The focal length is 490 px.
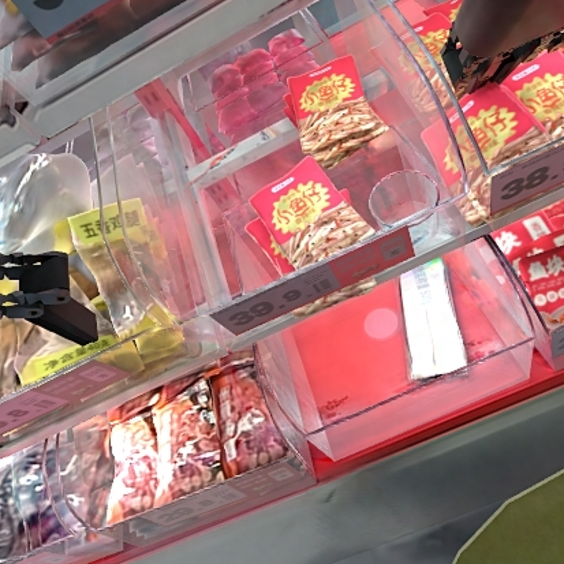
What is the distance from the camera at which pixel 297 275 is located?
368 millimetres

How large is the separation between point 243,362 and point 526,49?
1.402 feet

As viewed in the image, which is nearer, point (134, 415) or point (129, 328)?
point (129, 328)

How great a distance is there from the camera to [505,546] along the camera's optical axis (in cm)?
50.4

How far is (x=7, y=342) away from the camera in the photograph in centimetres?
49.8

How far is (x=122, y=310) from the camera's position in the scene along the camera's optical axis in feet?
1.40

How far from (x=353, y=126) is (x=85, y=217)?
278 mm

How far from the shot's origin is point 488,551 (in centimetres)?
50.8

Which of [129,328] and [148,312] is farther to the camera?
[129,328]

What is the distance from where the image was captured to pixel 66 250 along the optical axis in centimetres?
51.7

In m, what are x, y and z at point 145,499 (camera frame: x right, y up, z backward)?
(-0.149, -0.236, -0.544)

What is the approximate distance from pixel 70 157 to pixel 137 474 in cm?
35.1

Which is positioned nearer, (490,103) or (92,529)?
(490,103)

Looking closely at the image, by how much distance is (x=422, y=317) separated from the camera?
0.60 meters

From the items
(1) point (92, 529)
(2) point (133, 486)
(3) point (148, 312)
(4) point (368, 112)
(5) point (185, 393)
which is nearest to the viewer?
(3) point (148, 312)

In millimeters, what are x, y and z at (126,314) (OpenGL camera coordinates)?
(-135, -28, -425)

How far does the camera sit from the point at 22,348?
1.586 ft

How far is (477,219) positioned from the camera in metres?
0.42

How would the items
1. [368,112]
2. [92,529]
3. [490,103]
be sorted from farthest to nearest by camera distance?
[92,529], [368,112], [490,103]

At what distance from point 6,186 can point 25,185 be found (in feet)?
0.05

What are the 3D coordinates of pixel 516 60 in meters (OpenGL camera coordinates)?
(0.183, 0.173, -0.380)

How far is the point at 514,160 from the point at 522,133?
0.07 meters

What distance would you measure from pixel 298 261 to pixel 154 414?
299 millimetres
